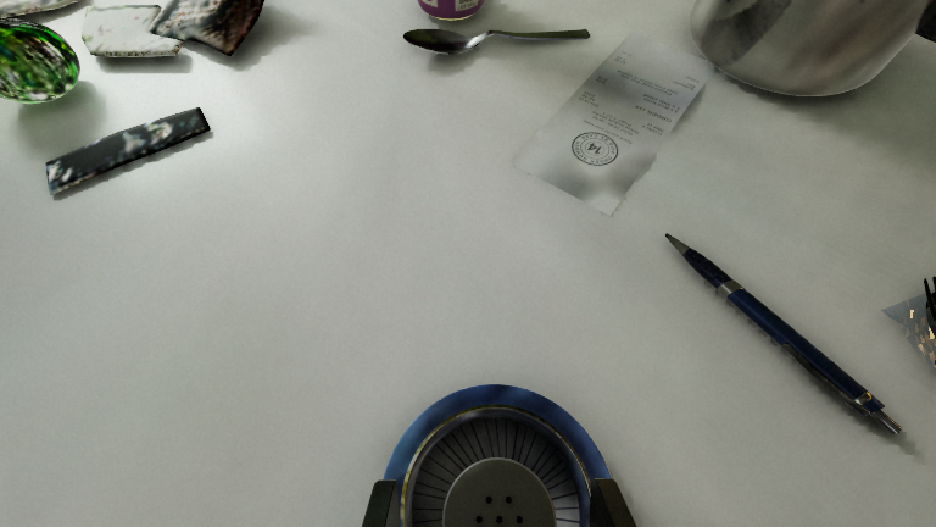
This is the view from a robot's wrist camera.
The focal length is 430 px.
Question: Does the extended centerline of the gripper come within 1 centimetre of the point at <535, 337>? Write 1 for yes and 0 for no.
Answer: 0

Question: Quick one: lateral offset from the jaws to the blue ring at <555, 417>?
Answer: Roughly 2.9 centimetres right.

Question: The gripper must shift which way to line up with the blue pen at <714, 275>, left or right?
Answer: That's right.

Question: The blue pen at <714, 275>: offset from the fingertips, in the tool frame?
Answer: You'd move 13.4 centimetres right, 3.8 centimetres up and 12.3 centimetres forward.

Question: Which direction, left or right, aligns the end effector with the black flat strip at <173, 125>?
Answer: Left, that's it.

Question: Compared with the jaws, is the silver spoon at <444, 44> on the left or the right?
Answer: Confirmed: left.

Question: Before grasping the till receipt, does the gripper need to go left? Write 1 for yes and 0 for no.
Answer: 0

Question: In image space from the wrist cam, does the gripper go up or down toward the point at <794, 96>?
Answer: Shift up.

